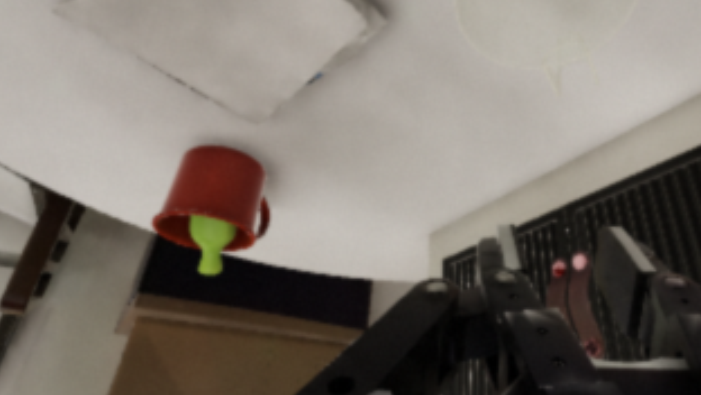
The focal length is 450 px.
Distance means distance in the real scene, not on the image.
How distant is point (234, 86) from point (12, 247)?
3.950ft

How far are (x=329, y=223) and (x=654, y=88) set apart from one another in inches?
16.73

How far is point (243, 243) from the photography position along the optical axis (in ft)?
1.665

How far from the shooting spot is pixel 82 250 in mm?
1445

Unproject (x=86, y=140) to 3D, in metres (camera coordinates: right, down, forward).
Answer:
(-0.240, -0.059, 0.516)

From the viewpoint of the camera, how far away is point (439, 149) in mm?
444

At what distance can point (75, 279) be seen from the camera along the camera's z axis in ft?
4.635

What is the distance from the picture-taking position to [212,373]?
112.6cm

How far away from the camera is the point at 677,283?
0.334ft

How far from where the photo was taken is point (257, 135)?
1.535ft

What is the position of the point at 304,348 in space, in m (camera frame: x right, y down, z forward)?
(-0.084, 0.384, 1.230)

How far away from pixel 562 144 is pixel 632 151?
0.215 feet

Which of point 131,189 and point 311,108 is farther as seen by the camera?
point 131,189

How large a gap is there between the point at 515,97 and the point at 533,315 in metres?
0.312

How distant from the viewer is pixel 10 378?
1.284 meters

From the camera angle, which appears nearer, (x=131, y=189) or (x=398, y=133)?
(x=398, y=133)

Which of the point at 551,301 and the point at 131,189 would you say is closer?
the point at 551,301

